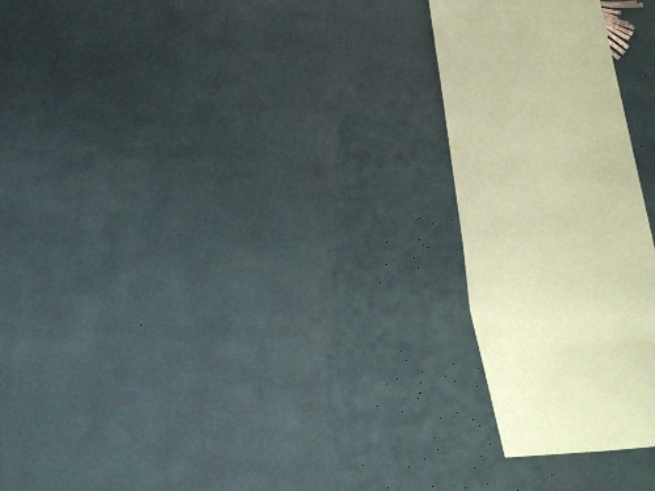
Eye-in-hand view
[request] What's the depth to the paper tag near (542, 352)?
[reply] 34.8cm
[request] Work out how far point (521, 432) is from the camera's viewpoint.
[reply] 33.6cm
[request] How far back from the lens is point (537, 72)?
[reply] 39.6cm
